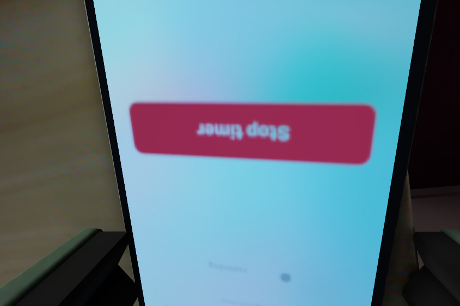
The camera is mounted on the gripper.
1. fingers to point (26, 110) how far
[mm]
around 92 mm
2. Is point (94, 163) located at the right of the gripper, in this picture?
no
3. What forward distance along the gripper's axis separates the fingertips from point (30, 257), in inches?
around 0.5 in
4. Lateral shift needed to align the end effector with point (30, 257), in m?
left 0.101 m
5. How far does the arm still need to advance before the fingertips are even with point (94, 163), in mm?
around 6 mm
